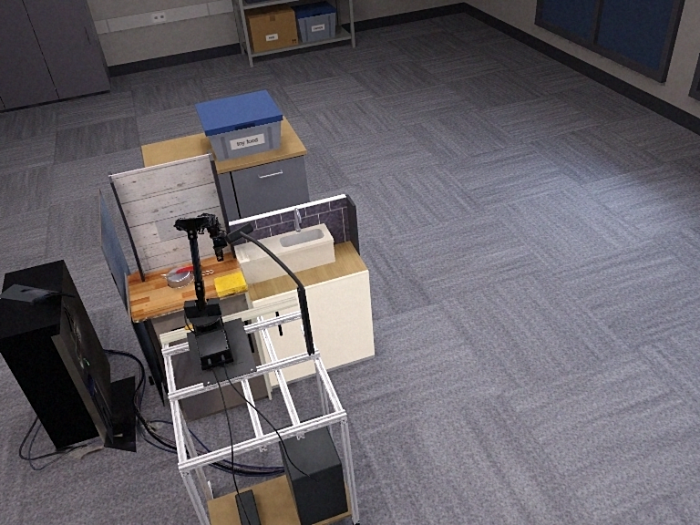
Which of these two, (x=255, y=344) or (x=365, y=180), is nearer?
(x=255, y=344)

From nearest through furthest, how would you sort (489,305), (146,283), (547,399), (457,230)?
(146,283) → (547,399) → (489,305) → (457,230)

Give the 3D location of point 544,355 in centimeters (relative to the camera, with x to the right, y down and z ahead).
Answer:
(82.3, 39.1, 263.9)

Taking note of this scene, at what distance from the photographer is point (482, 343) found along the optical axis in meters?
2.72

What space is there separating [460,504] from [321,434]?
56.6cm

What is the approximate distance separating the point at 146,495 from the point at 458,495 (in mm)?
1110

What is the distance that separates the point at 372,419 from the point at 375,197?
5.455 feet

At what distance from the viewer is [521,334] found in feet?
9.00

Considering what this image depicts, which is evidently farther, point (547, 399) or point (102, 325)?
point (102, 325)

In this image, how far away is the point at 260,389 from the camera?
98.57 inches

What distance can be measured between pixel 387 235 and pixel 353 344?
98.6 centimetres

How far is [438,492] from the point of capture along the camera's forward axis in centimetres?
216.5

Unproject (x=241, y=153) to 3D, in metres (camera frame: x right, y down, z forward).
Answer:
(-0.512, -0.512, 2.934)

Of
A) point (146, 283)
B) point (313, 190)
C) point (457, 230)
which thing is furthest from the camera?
point (313, 190)

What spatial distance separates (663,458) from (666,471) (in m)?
0.05

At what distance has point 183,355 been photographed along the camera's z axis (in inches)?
89.58

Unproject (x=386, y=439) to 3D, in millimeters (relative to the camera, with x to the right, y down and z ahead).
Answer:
(136, 670, 2357)

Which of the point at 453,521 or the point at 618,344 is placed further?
the point at 618,344

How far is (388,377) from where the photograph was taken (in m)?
2.60

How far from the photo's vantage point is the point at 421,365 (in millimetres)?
2646

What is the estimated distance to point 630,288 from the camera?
9.622 ft

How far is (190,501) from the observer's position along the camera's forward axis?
7.251 ft

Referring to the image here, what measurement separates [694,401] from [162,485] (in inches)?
79.67
